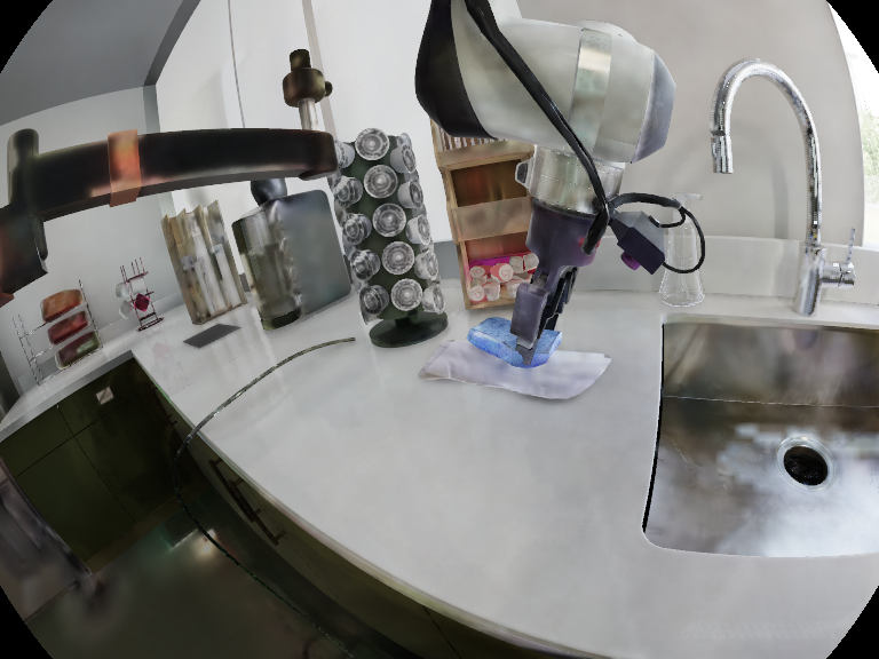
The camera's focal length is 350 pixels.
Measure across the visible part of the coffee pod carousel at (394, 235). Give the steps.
Actual span: about 14.7 cm
Edge pixels: (343, 248), (430, 227)
Span in the image = sqrt((430 - 343)^2 + (248 - 227)^2) = 89 px
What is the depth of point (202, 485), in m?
1.470
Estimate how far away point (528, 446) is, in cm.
30.0
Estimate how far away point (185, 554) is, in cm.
106.5
